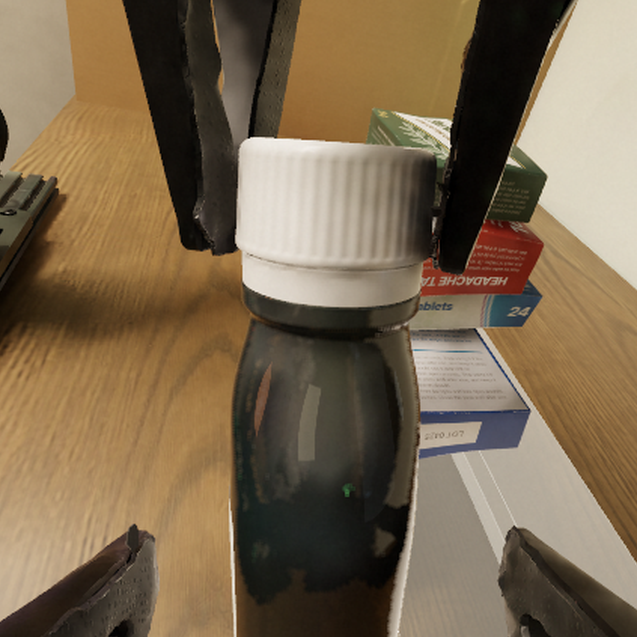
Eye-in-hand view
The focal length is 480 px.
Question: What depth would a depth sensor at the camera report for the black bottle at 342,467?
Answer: 2.6 inches

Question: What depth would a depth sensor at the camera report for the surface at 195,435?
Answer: 12.7 inches

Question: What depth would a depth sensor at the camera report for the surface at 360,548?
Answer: 2.6 inches

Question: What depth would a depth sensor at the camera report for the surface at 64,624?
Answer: 2.3 inches

